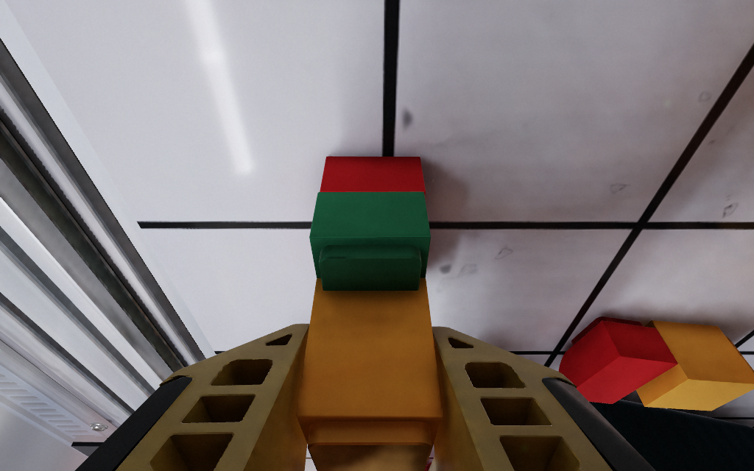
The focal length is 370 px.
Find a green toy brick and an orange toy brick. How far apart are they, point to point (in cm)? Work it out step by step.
Green toy brick: pixel (359, 259), depth ≈ 9.4 cm
Orange toy brick: pixel (358, 408), depth ≈ 8.0 cm
Difference across the image ≈ 3.1 cm
Depth difference = 9.4 − 8.0 = 1.4 cm
Straight-line distance = √(difference across the image² + depth difference²) = √(3.1² + 1.4²) = 3.4 cm
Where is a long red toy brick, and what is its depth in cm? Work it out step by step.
Pixel: (339, 167)
Edge pixels: (323, 172), (423, 176)
Size in the image = √((423 − 323)² + (176 − 172)²) = 100 px
Real size ≈ 3.1 cm
Depth = focal length × real size / size in the image = 370 × 3.1 / 100 = 11.5 cm
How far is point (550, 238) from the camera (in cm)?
15.1
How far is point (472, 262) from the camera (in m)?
0.161
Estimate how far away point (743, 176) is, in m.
0.130
